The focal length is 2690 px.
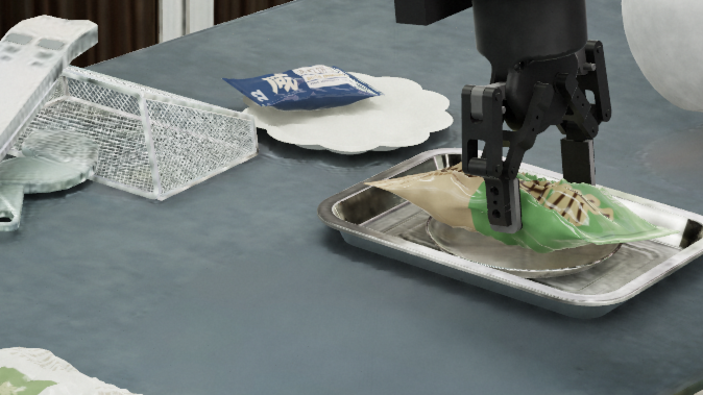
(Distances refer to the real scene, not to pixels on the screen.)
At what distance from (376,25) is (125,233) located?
48.9 centimetres

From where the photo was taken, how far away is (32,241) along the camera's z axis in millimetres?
1828

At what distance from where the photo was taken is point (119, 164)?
1958 mm

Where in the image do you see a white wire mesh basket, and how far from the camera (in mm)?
(128, 89), 1878 mm

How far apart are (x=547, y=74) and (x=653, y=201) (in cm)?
14.1

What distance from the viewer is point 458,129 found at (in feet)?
6.72

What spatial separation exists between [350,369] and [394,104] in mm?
463

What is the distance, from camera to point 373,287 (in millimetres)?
1775

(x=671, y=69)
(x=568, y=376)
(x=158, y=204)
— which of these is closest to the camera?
(x=671, y=69)

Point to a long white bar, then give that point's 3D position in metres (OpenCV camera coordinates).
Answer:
[34, 56], at (-0.225, -0.100, 1.908)

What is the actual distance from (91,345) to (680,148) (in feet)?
1.81

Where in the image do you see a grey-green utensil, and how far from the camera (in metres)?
(50,151), 1.945 metres

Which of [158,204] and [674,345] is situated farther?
[158,204]

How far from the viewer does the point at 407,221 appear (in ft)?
6.15

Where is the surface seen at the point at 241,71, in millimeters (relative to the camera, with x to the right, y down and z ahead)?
(-88, -101, 2153)

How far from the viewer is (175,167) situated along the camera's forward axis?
191.2 centimetres

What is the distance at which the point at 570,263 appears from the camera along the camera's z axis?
1.81m

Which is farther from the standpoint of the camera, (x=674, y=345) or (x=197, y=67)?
(x=197, y=67)

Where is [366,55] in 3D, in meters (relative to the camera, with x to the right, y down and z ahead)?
(0.012, -0.116, 2.196)

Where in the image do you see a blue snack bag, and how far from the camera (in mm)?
(300, 85), 2048 mm

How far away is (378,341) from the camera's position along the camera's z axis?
1.70 m

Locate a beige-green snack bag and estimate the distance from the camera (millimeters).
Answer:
(543, 227), 1774 millimeters
